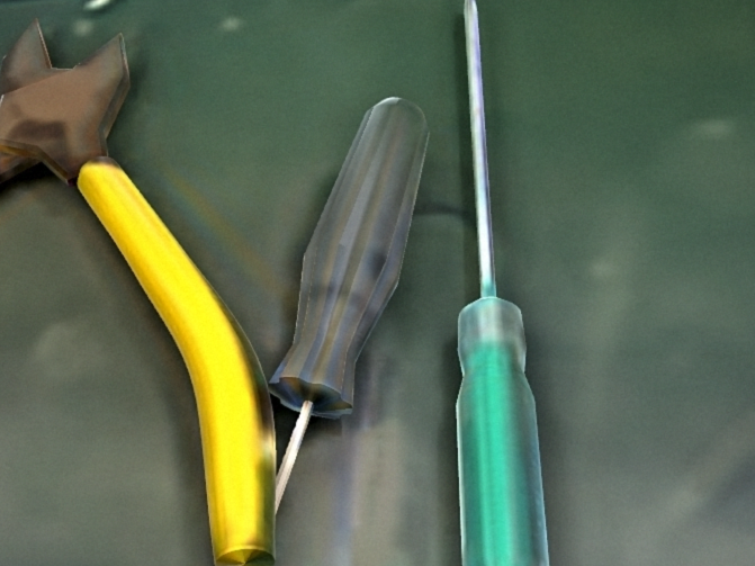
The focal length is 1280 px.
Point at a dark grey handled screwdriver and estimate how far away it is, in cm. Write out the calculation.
Pixel: (380, 221)
Endpoints: (300, 291), (378, 319)
Span in the image = sqrt((378 - 300)^2 + (319 - 291)^2) = 83 px
True span ≈ 1.4 cm
Distance from the camera = focal length * true span / span in the image = 1280 * 1.4 / 83 = 21.6 cm
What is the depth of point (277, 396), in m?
0.207
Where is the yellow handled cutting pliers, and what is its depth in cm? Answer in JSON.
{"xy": [216, 364], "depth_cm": 20.1}
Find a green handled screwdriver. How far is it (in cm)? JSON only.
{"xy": [492, 475], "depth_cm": 19.0}
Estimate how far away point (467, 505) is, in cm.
19.0
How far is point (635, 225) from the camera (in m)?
0.226
